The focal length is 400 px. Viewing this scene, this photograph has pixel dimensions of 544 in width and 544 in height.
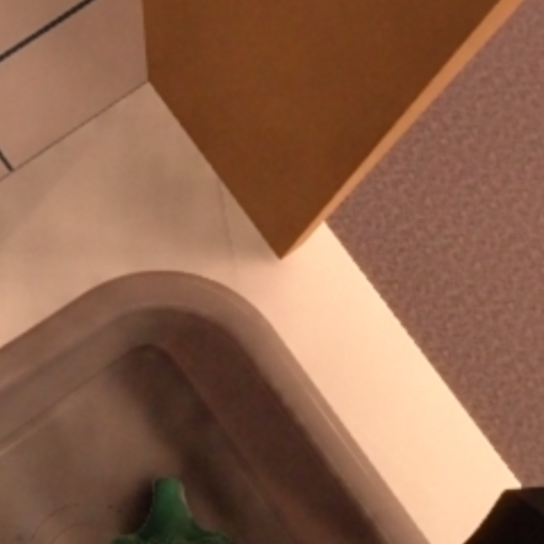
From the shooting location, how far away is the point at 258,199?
0.129 metres

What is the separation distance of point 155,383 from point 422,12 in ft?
0.511

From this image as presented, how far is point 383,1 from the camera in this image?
7.1cm

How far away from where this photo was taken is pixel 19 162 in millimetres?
125

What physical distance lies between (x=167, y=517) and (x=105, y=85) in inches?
6.15

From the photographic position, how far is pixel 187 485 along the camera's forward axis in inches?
6.46

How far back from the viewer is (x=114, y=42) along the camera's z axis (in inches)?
4.87

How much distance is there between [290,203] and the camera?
4.59 inches

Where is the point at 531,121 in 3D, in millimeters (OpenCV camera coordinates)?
(459, -252, 1064)

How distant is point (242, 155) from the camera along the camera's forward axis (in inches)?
4.85

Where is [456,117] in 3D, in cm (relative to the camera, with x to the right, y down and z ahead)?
(31.4, -26.7, 102.5)

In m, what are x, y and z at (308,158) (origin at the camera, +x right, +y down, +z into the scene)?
(0.004, -0.022, 0.101)

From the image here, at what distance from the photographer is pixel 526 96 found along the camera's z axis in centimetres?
107.8

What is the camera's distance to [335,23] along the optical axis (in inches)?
3.08
